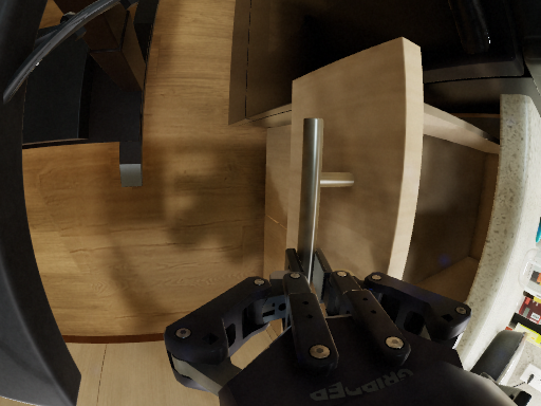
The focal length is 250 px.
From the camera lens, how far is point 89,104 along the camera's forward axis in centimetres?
56.0

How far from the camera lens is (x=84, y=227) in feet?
2.416

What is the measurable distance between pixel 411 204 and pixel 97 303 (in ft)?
3.710

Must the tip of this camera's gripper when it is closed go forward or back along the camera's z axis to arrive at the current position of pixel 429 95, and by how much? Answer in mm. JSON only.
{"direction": "forward", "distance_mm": 67}

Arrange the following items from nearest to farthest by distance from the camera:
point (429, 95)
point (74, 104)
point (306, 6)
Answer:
point (429, 95) < point (306, 6) < point (74, 104)

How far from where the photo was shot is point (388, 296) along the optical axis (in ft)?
0.380

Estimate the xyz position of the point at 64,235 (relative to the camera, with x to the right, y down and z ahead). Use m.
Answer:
(-0.778, 0.122, 0.708)

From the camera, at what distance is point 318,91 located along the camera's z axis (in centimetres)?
18.3

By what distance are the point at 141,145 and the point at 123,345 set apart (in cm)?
78.2

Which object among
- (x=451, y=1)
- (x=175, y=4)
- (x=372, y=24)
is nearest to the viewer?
(x=451, y=1)

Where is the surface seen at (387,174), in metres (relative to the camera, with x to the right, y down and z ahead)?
(0.065, -0.016, 0.128)

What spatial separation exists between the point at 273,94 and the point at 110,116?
1.673ft

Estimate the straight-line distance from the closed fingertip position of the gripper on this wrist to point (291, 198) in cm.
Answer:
8.8

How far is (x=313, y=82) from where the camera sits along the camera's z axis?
18.9 centimetres

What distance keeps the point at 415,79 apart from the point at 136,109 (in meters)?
0.744

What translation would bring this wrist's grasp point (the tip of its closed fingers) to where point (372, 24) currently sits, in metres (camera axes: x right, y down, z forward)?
(0.087, -0.232, 0.035)

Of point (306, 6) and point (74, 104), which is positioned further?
point (74, 104)

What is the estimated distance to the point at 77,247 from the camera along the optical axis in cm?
73.7

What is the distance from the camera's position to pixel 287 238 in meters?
0.254

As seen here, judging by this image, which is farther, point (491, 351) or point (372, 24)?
point (491, 351)

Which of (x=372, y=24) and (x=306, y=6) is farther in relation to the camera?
(x=306, y=6)

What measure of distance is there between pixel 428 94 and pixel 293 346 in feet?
0.969

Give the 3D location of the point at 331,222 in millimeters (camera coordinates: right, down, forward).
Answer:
(46, 15, 182)

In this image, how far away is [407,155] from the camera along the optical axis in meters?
0.116

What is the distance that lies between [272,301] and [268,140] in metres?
0.757

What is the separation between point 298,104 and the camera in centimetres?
21.5

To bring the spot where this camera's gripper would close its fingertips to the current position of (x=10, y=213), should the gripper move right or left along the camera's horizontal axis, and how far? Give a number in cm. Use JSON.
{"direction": "left", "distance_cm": 10.4}
